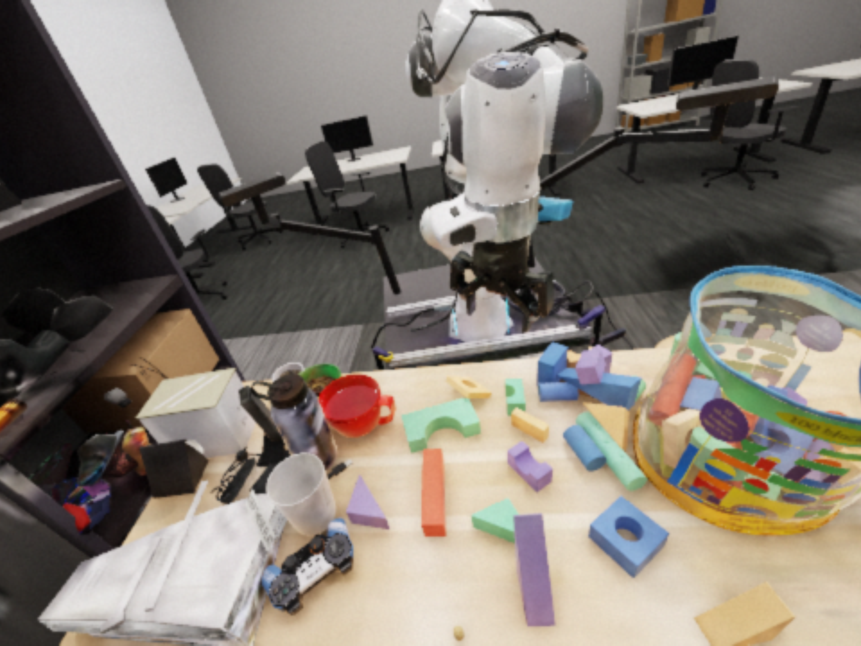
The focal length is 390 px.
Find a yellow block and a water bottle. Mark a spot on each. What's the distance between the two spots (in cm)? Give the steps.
Yellow block: pixel (747, 627), depth ≈ 47.5 cm
Water bottle: pixel (295, 424), depth ≈ 71.9 cm
Offset in the image plane ≈ 63.8 cm
Depth offset = 71.9 - 47.5 = 24.4 cm
Distance = √(offset in the image plane² + depth offset²) = √(63.8² + 24.4²) = 68.3 cm
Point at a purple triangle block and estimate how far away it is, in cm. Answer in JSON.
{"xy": [368, 512], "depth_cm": 67.9}
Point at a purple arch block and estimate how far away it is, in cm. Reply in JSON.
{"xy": [522, 465], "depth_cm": 71.8}
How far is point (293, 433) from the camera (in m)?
0.731
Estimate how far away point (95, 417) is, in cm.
144.0
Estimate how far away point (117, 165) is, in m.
1.275
